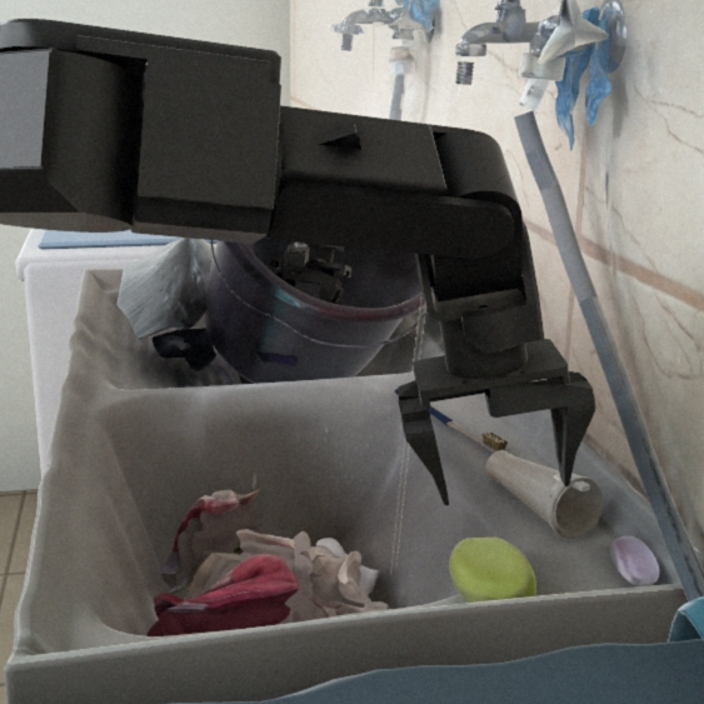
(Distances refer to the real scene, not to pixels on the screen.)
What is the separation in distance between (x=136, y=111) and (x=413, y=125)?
0.171 meters

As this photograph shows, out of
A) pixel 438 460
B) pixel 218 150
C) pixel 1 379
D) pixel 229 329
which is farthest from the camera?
pixel 1 379

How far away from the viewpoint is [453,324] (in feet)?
2.203

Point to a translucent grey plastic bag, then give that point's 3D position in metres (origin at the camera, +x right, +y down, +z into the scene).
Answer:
(159, 300), at (-0.267, -0.071, 1.363)

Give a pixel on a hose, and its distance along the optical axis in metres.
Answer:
(692, 580), 0.711 metres

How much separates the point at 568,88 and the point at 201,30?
1783mm

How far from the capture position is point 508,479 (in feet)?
2.948

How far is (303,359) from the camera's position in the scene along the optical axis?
50.70 inches

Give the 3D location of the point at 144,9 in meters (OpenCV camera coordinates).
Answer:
(-0.516, -0.853, 2.421)

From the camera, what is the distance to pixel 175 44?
21.39 inches

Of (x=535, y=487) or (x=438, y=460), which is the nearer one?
(x=438, y=460)

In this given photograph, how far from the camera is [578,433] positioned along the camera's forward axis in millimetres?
691

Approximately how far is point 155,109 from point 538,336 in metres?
0.293

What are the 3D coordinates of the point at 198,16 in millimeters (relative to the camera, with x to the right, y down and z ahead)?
(-387, -844, 2453)

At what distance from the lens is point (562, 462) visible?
0.719 meters

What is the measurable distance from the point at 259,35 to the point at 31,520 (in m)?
1.402

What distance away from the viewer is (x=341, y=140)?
0.579m

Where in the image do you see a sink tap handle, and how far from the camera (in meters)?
(572, 19), 0.784 meters

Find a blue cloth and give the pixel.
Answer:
(564,115)

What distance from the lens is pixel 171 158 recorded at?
540mm

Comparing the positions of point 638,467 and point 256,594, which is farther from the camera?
point 256,594
